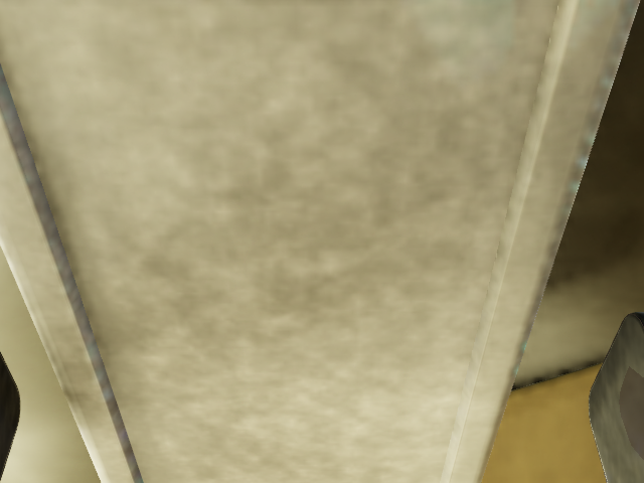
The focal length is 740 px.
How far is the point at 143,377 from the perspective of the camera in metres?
0.09

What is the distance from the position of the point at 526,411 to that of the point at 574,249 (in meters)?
0.05

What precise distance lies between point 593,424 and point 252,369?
0.151 ft

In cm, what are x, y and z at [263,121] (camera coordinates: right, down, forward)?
(-0.5, -1.0, 6.0)

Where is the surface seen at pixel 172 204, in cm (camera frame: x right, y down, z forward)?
(-1.3, -0.3, 6.6)

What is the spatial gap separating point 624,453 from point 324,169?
0.172 feet

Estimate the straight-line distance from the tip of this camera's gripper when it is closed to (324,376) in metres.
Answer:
0.02

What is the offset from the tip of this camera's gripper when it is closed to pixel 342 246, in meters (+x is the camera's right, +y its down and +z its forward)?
(0.004, -0.007, -0.029)

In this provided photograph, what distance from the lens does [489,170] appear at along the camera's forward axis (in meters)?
0.06

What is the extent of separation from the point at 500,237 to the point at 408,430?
0.113 ft

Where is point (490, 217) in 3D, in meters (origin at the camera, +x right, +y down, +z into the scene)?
(0.015, -0.002, 0.068)

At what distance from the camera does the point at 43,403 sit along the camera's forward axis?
188 mm

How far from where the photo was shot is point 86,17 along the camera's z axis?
0.05 m

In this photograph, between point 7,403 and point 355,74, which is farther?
point 7,403

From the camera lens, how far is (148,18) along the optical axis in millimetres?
53

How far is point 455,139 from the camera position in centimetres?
6.1

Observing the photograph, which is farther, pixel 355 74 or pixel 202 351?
pixel 202 351

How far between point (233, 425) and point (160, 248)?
0.104ft

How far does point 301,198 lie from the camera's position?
0.07m

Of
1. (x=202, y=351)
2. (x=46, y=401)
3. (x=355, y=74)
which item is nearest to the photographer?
(x=355, y=74)

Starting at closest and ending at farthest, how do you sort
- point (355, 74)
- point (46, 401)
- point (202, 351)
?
point (355, 74) → point (202, 351) → point (46, 401)

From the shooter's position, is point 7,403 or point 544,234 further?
point 7,403

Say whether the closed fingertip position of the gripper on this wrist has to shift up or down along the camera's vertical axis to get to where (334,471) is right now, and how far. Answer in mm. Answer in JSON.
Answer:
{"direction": "down", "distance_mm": 24}

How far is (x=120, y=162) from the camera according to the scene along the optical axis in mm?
63

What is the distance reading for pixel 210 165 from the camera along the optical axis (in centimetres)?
6.3

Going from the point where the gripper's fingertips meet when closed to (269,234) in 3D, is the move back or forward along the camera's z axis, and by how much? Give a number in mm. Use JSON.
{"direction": "back", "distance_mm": 30}

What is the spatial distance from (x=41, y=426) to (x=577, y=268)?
0.14 metres
